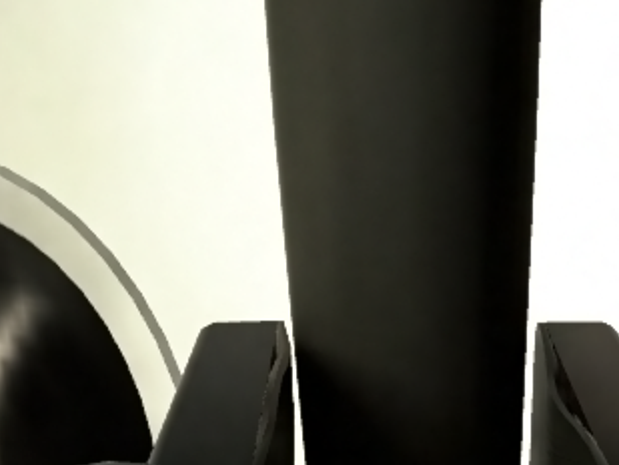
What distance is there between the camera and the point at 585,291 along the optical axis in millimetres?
169

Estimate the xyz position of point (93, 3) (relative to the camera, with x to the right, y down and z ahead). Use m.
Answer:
(-0.033, -0.035, 0.196)

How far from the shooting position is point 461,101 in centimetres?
9.0

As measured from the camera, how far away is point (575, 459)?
0.080 meters

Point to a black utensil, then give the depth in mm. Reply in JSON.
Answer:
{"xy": [383, 235], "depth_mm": 92}

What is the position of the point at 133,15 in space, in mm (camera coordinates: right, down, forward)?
(-26, -33, 193)

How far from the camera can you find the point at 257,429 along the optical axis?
0.081 meters

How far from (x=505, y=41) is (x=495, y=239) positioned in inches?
0.56

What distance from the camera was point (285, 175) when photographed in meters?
0.097

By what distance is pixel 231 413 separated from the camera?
0.274ft

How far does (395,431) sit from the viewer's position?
0.095 meters

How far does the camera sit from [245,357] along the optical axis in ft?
0.313
